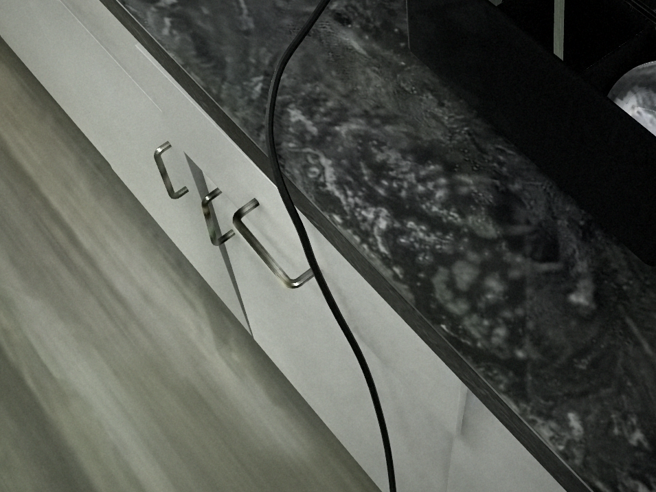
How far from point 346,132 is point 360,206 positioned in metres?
0.071

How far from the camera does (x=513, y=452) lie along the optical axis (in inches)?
26.91

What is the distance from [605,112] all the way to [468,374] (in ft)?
0.668

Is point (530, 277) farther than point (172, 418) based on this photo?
No

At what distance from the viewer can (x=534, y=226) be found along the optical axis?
64.9 centimetres

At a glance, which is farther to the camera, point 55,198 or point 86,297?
point 55,198

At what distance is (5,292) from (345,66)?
111.7cm

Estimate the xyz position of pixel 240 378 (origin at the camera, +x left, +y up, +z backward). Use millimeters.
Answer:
(150, -229, -1517)

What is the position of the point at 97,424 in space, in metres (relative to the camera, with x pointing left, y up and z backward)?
(0.390, -0.302, -1.497)

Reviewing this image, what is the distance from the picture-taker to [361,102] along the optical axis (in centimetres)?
72.0

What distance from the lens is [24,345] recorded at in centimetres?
158.4

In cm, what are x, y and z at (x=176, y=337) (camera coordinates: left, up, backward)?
(26.9, -16.2, -156.7)

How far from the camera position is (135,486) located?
143.8 cm

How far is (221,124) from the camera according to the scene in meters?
0.756

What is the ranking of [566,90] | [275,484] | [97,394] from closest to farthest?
[566,90]
[275,484]
[97,394]

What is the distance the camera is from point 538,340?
0.603m

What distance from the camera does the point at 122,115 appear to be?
1.212 m

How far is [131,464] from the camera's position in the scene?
1.456 meters

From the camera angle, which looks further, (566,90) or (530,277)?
(530,277)

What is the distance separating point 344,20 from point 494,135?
0.176m

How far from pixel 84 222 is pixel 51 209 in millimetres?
77

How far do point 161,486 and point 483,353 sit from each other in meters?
0.967

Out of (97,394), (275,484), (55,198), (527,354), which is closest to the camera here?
(527,354)
